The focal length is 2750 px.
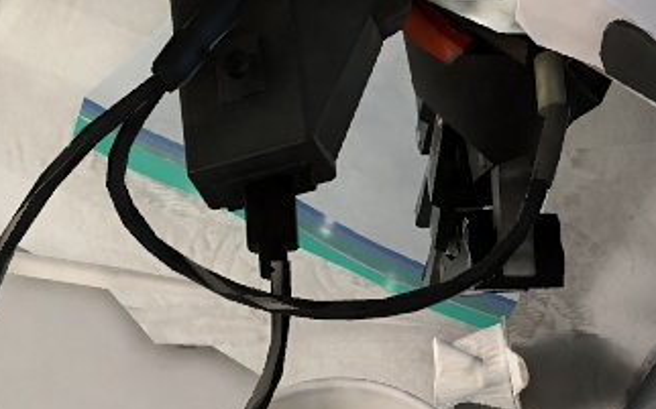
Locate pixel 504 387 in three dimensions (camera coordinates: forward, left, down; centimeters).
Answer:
(92.7, -5.9, 6.1)

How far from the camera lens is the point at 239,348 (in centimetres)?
95.9

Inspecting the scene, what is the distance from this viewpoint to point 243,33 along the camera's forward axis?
71.9cm

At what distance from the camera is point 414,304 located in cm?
68.8

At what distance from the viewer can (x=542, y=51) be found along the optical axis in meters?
0.746

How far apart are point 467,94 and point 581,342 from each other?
22.2cm

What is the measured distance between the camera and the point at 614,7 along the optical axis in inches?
27.35

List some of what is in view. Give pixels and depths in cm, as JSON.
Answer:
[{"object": "small white creamer pod", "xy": [489, 353], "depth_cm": 92.9}]

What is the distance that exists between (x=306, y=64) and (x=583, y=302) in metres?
0.288

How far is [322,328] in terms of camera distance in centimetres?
96.3

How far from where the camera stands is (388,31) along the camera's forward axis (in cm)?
73.7

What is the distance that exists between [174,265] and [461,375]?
0.238 meters

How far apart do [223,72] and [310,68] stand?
0.075 ft

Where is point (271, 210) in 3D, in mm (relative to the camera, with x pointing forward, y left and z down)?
(701, 14, 2)

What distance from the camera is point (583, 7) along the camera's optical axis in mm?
701
